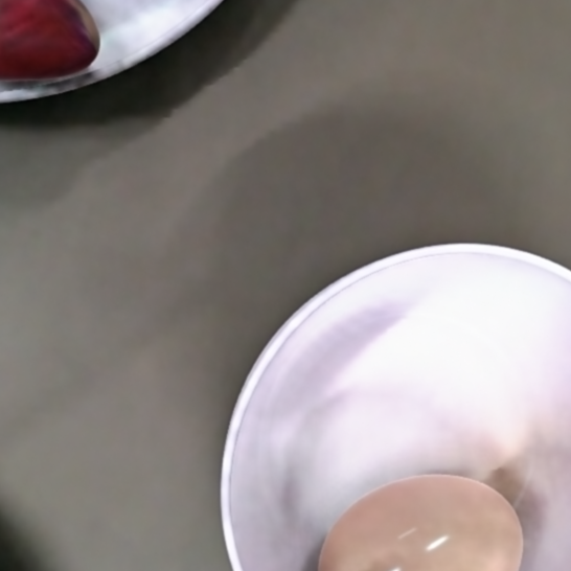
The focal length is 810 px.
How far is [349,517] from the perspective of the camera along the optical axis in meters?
0.212

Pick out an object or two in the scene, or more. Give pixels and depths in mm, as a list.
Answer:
- strawberry (39, 23): 182 mm

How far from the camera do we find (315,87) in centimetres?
23.5

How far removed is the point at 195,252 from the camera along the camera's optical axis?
0.759 feet

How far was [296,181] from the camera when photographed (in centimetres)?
23.5

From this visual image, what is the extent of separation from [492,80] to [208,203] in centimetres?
9.2

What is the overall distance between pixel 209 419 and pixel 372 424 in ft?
0.157

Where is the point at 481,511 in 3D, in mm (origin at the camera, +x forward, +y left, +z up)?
(207, -50, -58)

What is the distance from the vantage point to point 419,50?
23.9 centimetres

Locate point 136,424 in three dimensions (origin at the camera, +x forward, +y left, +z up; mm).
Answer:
(231, 43, -40)

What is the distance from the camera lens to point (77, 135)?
0.224 m

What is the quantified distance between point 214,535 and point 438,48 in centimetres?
15.8

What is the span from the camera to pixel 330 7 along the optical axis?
0.234 metres

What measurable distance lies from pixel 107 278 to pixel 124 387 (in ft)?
0.103

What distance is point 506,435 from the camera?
24.4 centimetres

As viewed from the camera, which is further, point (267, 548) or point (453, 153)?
point (453, 153)

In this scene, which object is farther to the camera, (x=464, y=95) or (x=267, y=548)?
(x=464, y=95)

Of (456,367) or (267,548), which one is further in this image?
(456,367)
